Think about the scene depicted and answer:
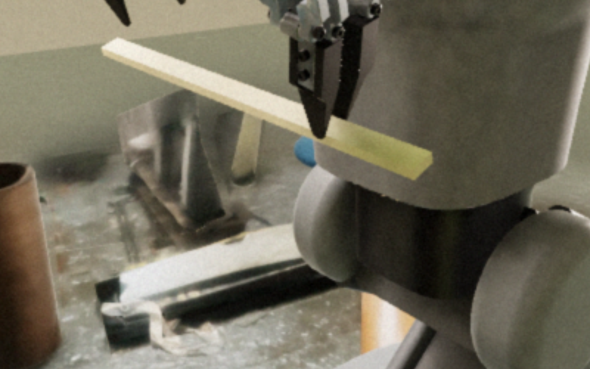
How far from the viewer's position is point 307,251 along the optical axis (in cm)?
66.1

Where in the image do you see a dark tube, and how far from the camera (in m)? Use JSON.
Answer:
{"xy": [16, 294], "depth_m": 1.328}

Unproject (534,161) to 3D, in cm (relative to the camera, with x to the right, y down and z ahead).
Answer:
(18.0, -1.8, 51.1)

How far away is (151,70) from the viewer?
409 millimetres

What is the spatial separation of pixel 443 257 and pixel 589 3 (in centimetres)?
21.4

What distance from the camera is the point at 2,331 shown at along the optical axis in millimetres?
1344

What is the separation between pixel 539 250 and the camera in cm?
49.0

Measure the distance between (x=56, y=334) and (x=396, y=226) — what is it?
3.655 ft

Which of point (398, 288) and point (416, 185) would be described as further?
point (398, 288)

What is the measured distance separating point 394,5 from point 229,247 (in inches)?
49.37

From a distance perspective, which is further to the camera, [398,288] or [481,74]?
[398,288]

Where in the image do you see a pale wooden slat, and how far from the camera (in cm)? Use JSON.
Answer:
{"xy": [186, 76], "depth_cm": 39.2}

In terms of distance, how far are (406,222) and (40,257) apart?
103.2 cm

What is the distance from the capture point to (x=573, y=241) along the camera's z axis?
1.616ft

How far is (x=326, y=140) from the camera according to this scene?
32.9 centimetres

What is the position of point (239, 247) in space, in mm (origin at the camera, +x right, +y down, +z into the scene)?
(-137, 154, 1634)

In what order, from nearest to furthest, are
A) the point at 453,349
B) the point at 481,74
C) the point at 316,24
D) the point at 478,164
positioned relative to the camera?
1. the point at 316,24
2. the point at 481,74
3. the point at 478,164
4. the point at 453,349

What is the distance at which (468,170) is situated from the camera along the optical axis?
47.2 centimetres

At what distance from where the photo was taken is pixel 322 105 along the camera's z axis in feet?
1.010
